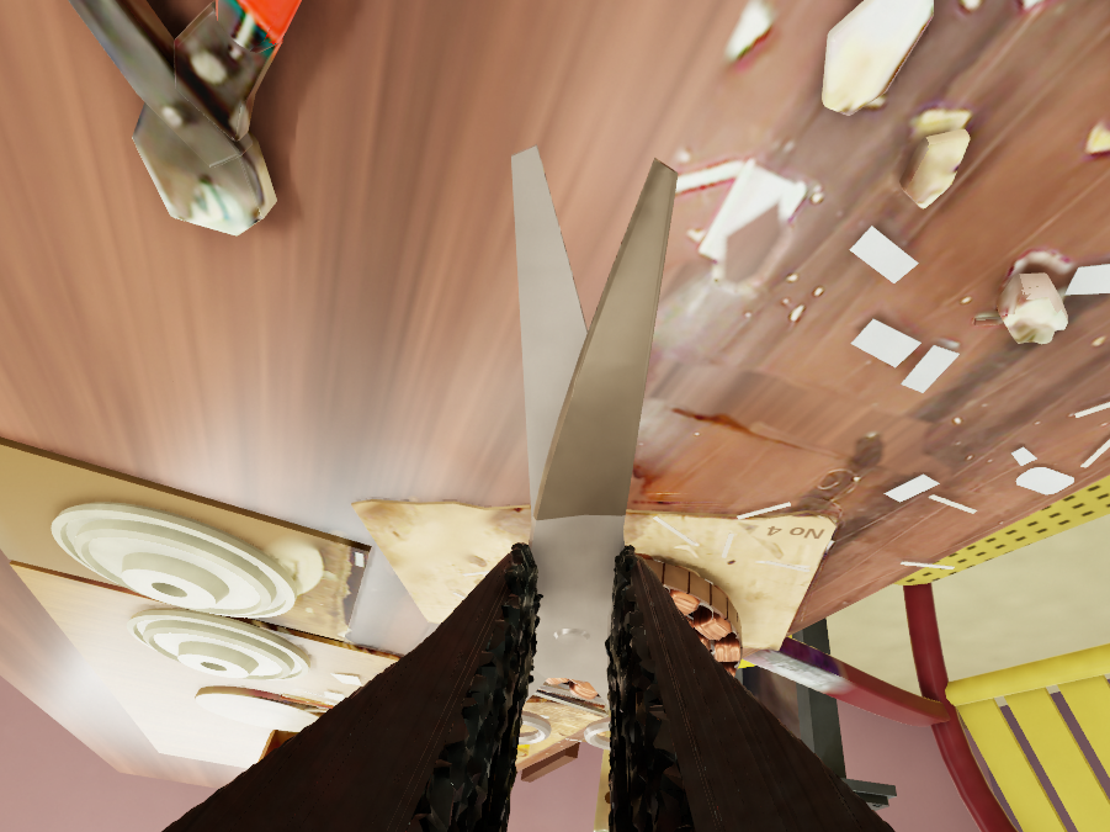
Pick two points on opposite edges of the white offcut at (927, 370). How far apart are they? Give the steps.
Real span ≈ 1.8 cm
Endpoints: (911, 388), (947, 348)
Span in pixels = √((947 − 911)² + (388 − 348)²) = 54 px
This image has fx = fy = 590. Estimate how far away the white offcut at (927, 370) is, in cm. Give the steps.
Depth = focal length × real span ÷ span in pixels = 590 × 1.8 ÷ 54 = 19.7 cm
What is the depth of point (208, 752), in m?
0.90
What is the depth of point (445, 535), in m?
0.33
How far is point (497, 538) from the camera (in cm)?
32.2
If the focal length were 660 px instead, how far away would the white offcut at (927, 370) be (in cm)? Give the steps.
Depth = focal length × real span ÷ span in pixels = 660 × 1.8 ÷ 54 = 22.0 cm
